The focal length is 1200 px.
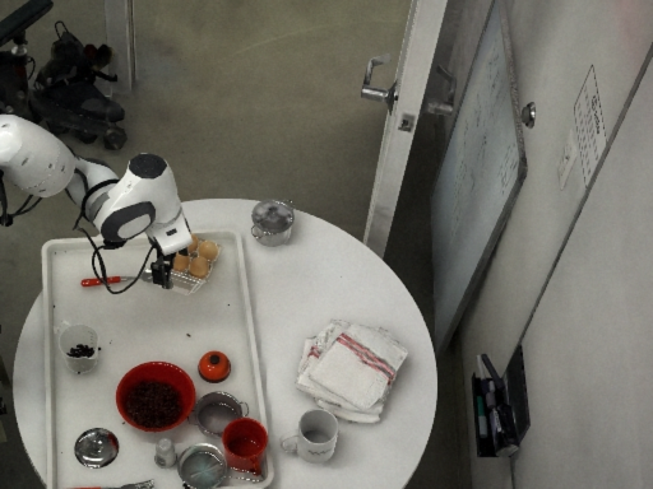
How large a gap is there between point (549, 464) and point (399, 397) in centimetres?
35.4

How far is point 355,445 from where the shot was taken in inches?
99.17

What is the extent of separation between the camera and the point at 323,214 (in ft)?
12.33

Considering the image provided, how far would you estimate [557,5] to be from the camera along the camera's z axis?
2580 mm

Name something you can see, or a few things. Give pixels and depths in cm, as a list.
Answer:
- red mug (240,437): 249.4 cm
- small container (161,460): 242.0 cm
- towel (356,378): 252.6 cm
- red bowl (181,377): 251.7 cm
- white folded towels (328,397): 252.9 cm
- clear jug (73,335): 254.4 cm

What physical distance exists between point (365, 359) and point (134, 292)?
0.55 m

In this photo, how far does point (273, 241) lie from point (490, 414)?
24.95 inches

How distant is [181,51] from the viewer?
161.28 inches

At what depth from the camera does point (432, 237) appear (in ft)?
12.25

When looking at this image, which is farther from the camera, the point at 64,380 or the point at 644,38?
the point at 64,380

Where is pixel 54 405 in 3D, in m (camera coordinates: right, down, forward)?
(-0.565, 0.335, 2.492)

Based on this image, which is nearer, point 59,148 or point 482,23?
point 59,148

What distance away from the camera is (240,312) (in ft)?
8.77

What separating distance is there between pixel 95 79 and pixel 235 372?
1565 mm

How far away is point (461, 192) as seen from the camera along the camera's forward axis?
3366mm

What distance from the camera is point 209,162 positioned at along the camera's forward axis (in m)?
3.83

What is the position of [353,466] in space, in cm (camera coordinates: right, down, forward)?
(5.7, 46.1, 249.0)

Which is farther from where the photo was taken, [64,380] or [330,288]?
[330,288]
